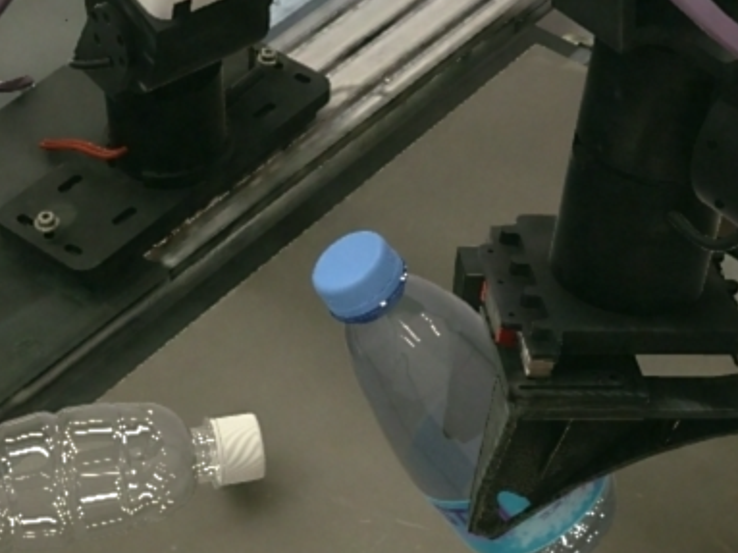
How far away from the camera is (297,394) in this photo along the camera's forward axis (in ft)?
3.210

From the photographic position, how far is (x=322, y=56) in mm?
1177

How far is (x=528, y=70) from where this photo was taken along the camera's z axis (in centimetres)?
115.8

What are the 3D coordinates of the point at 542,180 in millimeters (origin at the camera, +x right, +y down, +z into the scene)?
(94, -52, 1090)

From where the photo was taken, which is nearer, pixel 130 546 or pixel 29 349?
pixel 130 546

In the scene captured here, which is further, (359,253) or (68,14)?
(68,14)

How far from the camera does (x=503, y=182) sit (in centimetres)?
108.9

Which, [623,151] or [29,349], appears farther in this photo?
[29,349]

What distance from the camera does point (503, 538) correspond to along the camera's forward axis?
2.494 ft

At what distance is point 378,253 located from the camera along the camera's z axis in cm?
70.6

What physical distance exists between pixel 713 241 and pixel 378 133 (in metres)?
0.500

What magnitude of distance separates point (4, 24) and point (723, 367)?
0.483 meters

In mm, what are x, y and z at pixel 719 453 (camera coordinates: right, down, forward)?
(166, 84, 950)

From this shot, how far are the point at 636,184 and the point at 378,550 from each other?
29.0cm

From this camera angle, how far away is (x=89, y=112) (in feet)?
3.628

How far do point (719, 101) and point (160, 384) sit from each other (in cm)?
41.9

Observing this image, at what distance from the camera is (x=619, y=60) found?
664 mm
